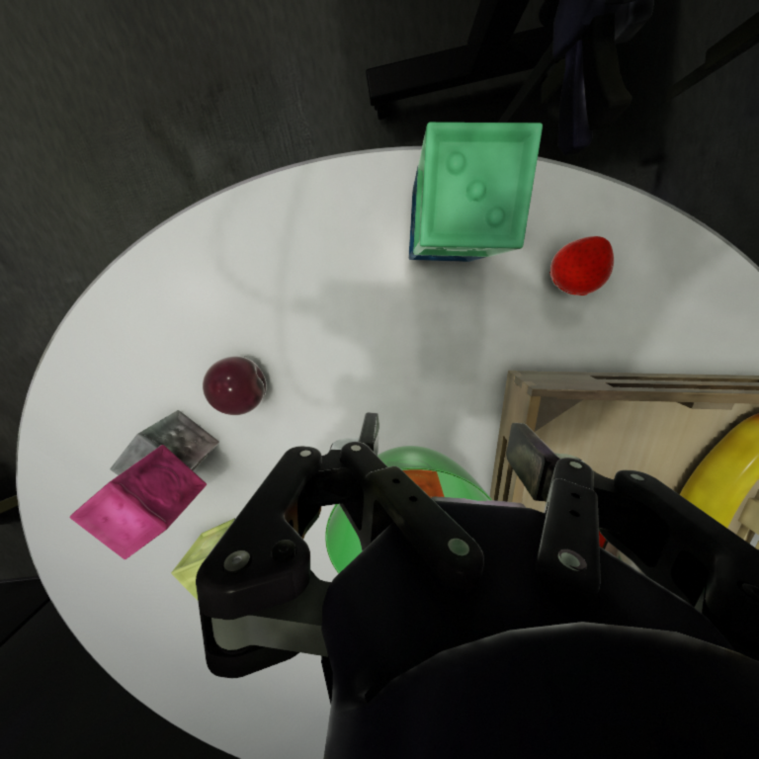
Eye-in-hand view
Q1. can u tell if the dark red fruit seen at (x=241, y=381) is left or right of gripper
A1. Left

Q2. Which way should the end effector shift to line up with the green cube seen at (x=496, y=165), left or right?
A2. Right

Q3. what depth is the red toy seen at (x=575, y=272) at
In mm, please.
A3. ~218 mm

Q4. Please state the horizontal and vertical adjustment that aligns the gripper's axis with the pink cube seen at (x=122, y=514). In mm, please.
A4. 232 mm to the left; 88 mm down

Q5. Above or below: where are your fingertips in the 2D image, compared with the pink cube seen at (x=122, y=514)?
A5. Above

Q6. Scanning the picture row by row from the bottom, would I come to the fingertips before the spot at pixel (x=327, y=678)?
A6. No

